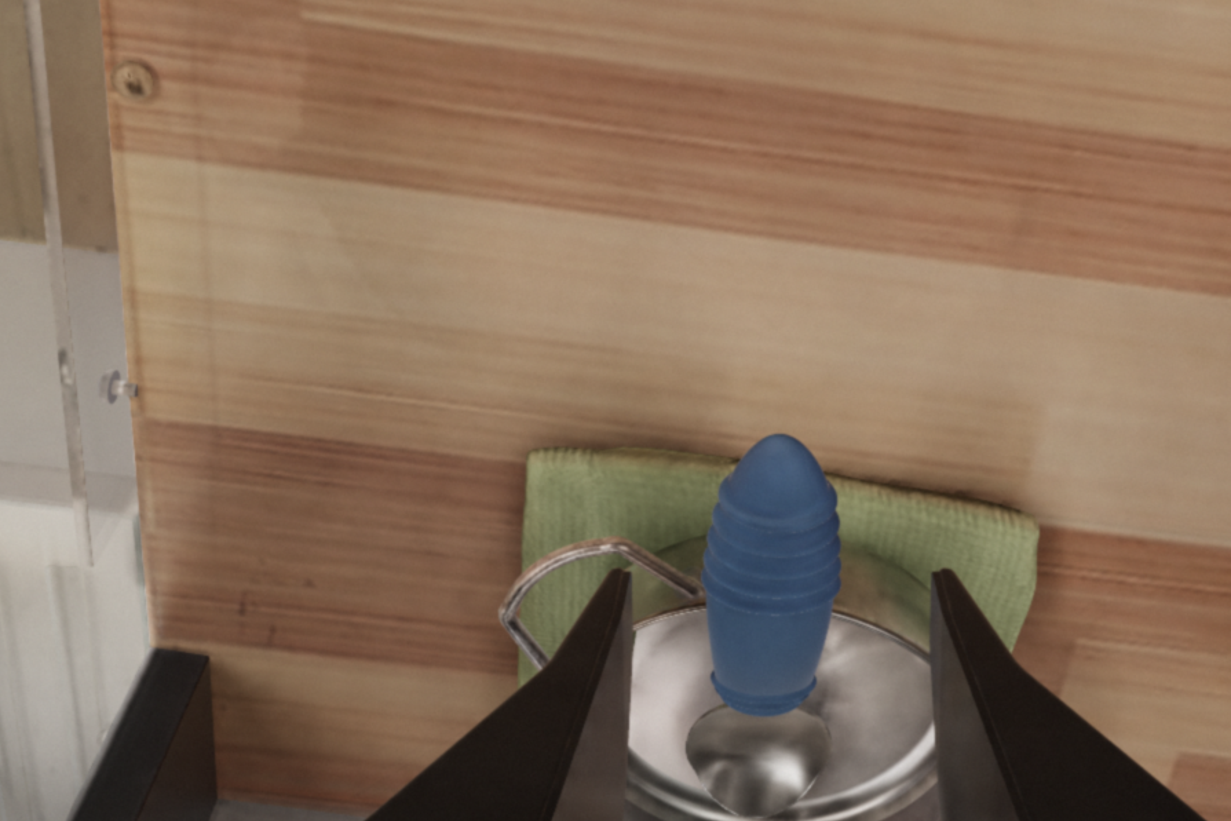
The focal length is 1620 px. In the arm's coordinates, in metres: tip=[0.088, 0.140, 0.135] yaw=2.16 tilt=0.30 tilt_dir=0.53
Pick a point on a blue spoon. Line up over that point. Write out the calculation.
Blue spoon: pixel (760, 668)
Going straight down, the gripper lands at: (789, 232)
Error right in the picture ≈ -0.004 m
Error up in the picture ≈ -0.064 m
Picture right, in the arm's axes = (cos(yaw), sin(yaw)) = (cos(2.16), sin(2.16)) = (-0.556, 0.831)
Picture up, in the arm's axes = (-sin(yaw), cos(yaw)) = (-0.831, -0.556)
Move = error right × picture right + error up × picture up = -0.004 × (-0.556, 0.831) + (-0.064) × (-0.831, -0.556) = (0.055, 0.032) m
Target = tip + move = (0.088, 0.140) + (0.055, 0.032) = (0.143, 0.172) m
Distance to move = √(0.055² + 0.032²) = 0.064 m
Lined up before the move (within 0.02 m)? 0.064 ≥ 0.02, so no
